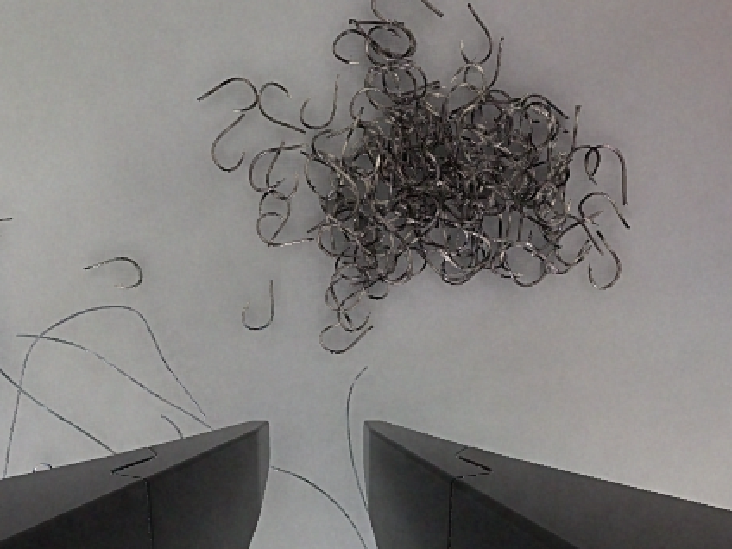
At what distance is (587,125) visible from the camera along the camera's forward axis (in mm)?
128

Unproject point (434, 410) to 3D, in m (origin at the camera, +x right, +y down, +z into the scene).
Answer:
(0.019, 0.043, 0.131)

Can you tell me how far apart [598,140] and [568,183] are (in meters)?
0.015

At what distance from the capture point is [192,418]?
121 mm

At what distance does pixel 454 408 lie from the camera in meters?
0.132

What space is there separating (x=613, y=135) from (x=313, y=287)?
3.89 inches

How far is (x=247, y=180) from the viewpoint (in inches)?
4.58

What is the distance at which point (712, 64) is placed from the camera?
0.429 ft

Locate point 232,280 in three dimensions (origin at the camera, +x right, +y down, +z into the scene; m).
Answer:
(-0.042, 0.002, 0.119)

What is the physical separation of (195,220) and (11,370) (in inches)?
2.86

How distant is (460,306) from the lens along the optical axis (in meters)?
0.128

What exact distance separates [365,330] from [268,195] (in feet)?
0.162

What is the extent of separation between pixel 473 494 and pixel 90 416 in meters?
0.126

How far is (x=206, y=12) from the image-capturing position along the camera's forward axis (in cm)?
11.0

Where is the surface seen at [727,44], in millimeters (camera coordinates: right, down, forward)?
(102, -66, 131)

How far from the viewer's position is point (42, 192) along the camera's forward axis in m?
0.109

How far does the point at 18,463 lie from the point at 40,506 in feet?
0.411

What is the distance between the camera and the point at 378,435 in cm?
7.2
